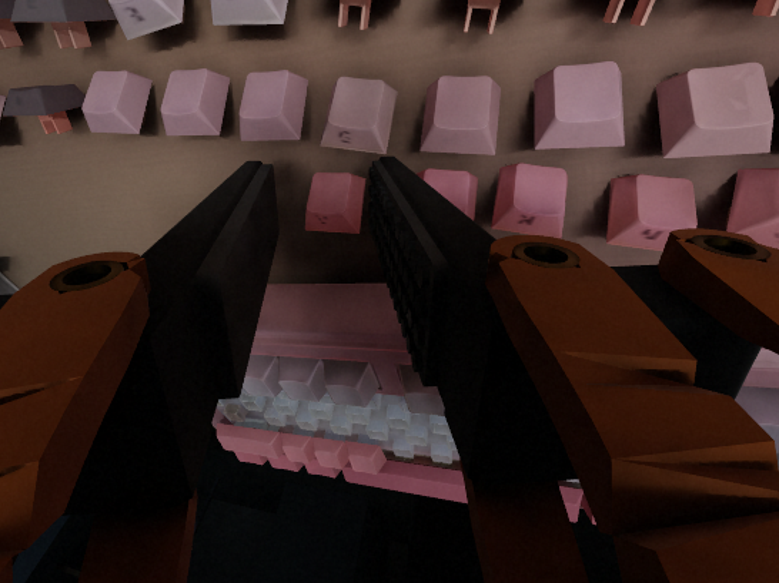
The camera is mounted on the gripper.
need to line the fingers up with the keycap @ (x=22, y=103), which way, left or right? Reply in plain English.
The lateral correction needed for the keycap @ (x=22, y=103) is to the left.
Tell me the sideways offset of the spot at (x=83, y=131) relative to the end effector. Measure in inches. Reply in plain English.
The side offset from the fingertips to the spot at (x=83, y=131) works out to 3.5 in to the left.
In tool terms, how much left/right and up/down until the tool tip points at the spot at (x=314, y=101) in inches? Reply in plain English.
Centering the claw on the spot at (x=314, y=101) means moving it 0.1 in to the left and 0.9 in up.
